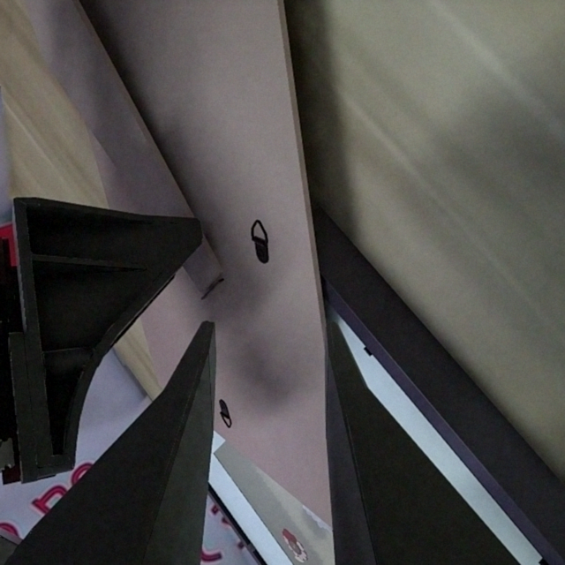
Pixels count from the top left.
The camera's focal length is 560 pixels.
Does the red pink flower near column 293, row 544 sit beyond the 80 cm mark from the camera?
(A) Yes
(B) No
B
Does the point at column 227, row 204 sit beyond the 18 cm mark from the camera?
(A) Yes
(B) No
A
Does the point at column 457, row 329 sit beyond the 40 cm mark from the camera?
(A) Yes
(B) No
B
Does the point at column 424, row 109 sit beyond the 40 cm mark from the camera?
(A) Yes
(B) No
B
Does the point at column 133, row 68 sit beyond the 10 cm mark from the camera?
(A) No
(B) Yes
B
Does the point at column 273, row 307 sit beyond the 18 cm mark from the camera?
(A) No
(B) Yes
B
